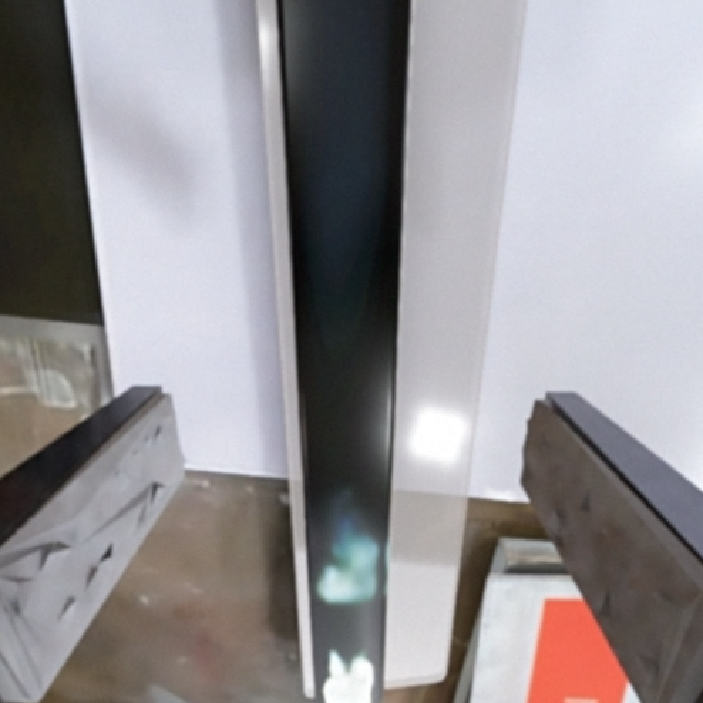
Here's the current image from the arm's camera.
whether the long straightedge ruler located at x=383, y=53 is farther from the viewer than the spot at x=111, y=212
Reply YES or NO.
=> NO
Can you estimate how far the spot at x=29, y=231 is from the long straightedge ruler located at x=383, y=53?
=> 100 mm
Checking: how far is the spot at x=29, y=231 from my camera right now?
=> 128 mm
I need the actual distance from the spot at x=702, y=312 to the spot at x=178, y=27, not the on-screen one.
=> 147 mm
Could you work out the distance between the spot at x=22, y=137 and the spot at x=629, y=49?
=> 144 mm
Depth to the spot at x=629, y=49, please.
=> 114 mm
